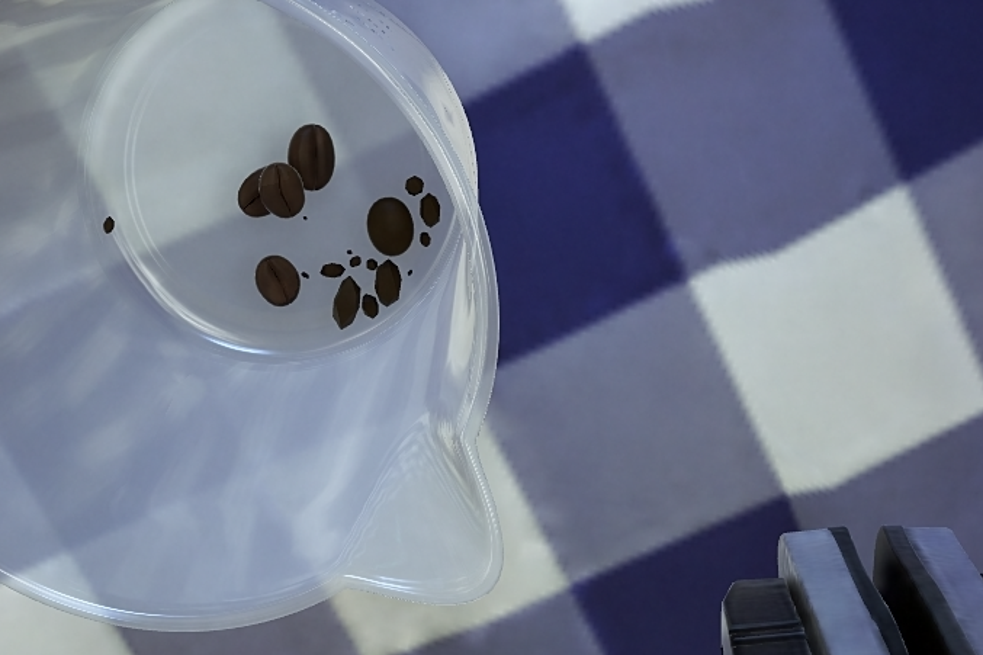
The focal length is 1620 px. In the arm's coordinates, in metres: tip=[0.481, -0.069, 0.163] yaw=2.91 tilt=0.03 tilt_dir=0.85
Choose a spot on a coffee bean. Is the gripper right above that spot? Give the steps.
Coffee bean: at (307, 147)
Going straight down, the gripper lands at: (743, 302)
Gap right in the image ≈ -0.070 m
Gap up in the image ≈ 0.031 m
Image right, in the arm's axes = (cos(yaw), sin(yaw)) = (cos(2.91), sin(2.91)) = (-0.973, 0.230)
Image up, in the arm's axes = (-sin(yaw), cos(yaw)) = (-0.230, -0.973)
Move = gap right * image right + gap up * image up = -0.070 * (-0.973, 0.230) + 0.031 * (-0.230, -0.973) = (0.061, -0.046) m
Target = tip + move = (0.481, -0.069) + (0.061, -0.046) = (0.542, -0.115) m
Length of the move = sqrt(0.061^2 + (-0.046)^2) = 0.076 m
Lined up (within 0.02 m)? 0.076 >= 0.02, so no
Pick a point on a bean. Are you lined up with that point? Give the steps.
Bean: at (386, 228)
Going straight down, the gripper lands at: (743, 302)
Gap right in the image ≈ -0.058 m
Gap up in the image ≈ 0.016 m
Image right, in the arm's axes = (cos(yaw), sin(yaw)) = (cos(2.91), sin(2.91)) = (-0.973, 0.230)
Image up, in the arm's axes = (-sin(yaw), cos(yaw)) = (-0.230, -0.973)
Move = gap right * image right + gap up * image up = -0.058 * (-0.973, 0.230) + 0.016 * (-0.230, -0.973) = (0.053, -0.029) m
Target = tip + move = (0.481, -0.069) + (0.053, -0.029) = (0.534, -0.098) m
Length of the move = sqrt(0.053^2 + (-0.029)^2) = 0.060 m
Lined up (within 0.02 m)? 0.060 >= 0.02, so no
